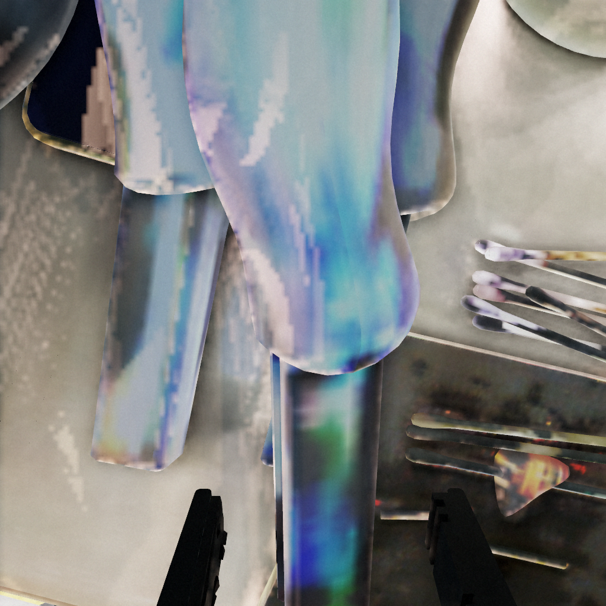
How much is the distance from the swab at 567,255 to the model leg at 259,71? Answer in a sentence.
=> The swab at 567,255 and the model leg at 259,71 sit about 11.3 cm from each other.
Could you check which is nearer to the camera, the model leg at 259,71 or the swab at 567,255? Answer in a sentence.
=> Out of the model leg at 259,71 and the swab at 567,255, closest to the camera is the model leg.
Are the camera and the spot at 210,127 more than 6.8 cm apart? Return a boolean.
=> True
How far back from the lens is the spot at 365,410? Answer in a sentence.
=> Along the camera's viewing axis, the spot at 365,410 is 10.4 cm out.
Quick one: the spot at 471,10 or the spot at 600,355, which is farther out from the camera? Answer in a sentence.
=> In this photo, of the spot at 600,355 and the spot at 471,10, the more distant one is the spot at 600,355.
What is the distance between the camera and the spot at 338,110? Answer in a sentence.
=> From the viewpoint of this photo, the spot at 338,110 is 7.4 cm away.
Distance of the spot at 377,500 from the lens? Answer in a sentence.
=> In this image, the depth of the spot at 377,500 is roughly 15.0 cm.
